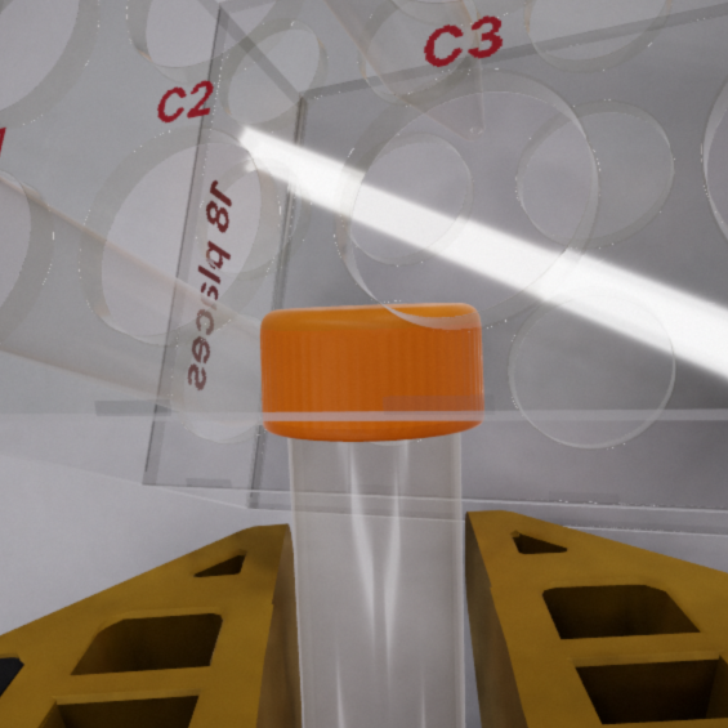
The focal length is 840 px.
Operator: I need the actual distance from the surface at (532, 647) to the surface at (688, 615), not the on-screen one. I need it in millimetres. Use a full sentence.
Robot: The straight-line distance between the surface at (532, 647) and the surface at (688, 615) is 14 mm.
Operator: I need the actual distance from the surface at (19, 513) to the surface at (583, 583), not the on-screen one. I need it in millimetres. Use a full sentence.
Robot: The straight-line distance between the surface at (19, 513) and the surface at (583, 583) is 125 mm.
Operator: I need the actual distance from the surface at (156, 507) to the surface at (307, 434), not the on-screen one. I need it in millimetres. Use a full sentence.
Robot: The straight-line distance between the surface at (156, 507) and the surface at (307, 434) is 87 mm.
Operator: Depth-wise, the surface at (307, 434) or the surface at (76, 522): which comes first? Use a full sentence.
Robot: In this photo, of the surface at (307, 434) and the surface at (76, 522), the one closer to the camera is the surface at (307, 434).
